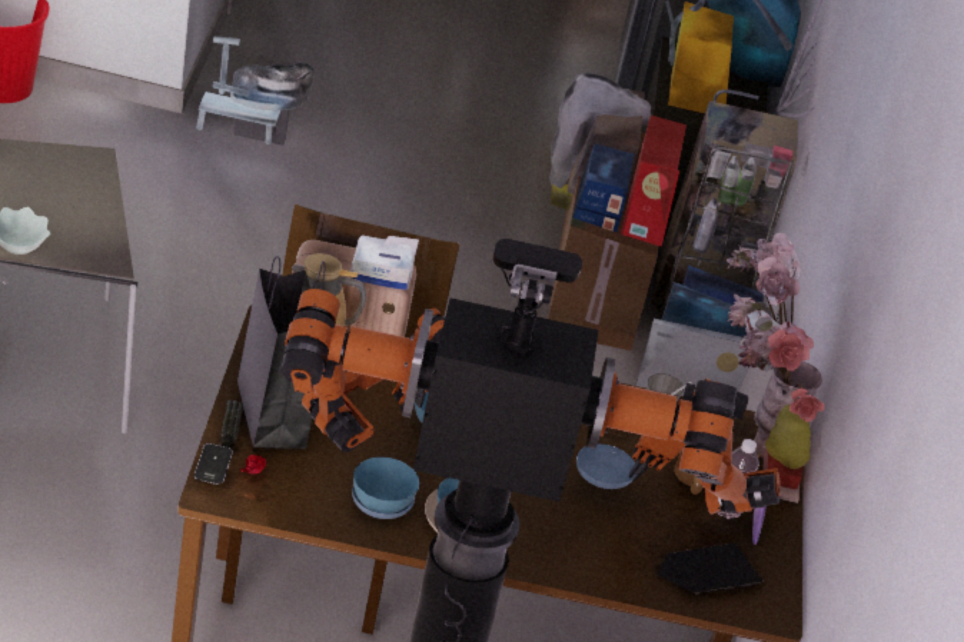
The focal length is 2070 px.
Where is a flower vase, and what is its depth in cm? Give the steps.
Position in the image: (777, 260)
Edge pixels: (744, 350), (810, 337)
Apparent span = √((810 − 744)² + (350 − 337)²) = 67 px
Real span ≈ 14.7 cm
Distance from the camera = focal length × real span ÷ apparent span = 2070 × 14.7 ÷ 67 = 454.2 cm
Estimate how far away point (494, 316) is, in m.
3.730
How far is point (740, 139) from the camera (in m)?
6.061
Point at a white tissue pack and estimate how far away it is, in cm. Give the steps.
Position in the image: (396, 273)
Edge pixels: (354, 254), (413, 265)
Apparent span = √((413 − 354)² + (265 − 254)²) = 60 px
Real span ≈ 13.4 cm
Distance from the camera = focal length × real span ÷ apparent span = 2070 × 13.4 ÷ 60 = 462.3 cm
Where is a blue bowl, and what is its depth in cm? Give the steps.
Position in the image: (381, 491)
Edge pixels: (353, 485), (419, 485)
Apparent span = 419 − 353 = 66 px
Real span ≈ 14.8 cm
Distance from the camera = focal length × real span ÷ apparent span = 2070 × 14.8 ÷ 66 = 464.2 cm
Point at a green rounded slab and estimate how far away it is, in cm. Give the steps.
Position in the image: (781, 448)
Edge pixels: (772, 427), (809, 446)
Apparent span = √((809 − 772)² + (446 − 427)²) = 42 px
Real span ≈ 9.7 cm
Distance from the camera = focal length × real span ÷ apparent span = 2070 × 9.7 ÷ 42 = 478.1 cm
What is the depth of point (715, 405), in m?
3.711
